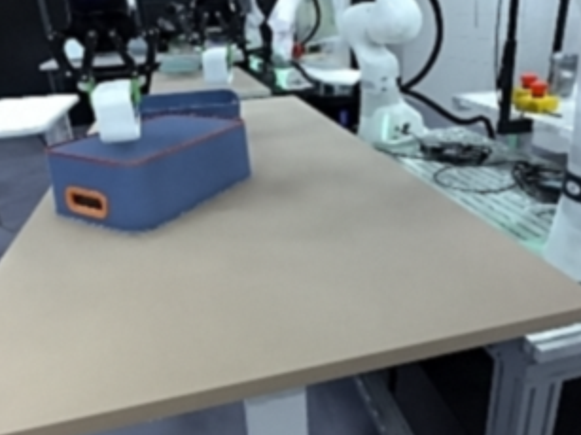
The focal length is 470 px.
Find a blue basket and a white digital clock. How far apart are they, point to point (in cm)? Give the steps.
Blue basket: pixel (150, 169), depth ≈ 59.5 cm
White digital clock: pixel (112, 120), depth ≈ 60.1 cm
Offset across the image ≈ 8.2 cm
Depth offset = 60.1 - 59.5 = 0.6 cm
Distance = √(offset across the image² + depth offset²) = √(8.2² + 0.6²) = 8.2 cm
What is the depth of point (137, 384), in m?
0.358
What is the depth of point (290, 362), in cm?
37.4
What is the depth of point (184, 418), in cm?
143.1
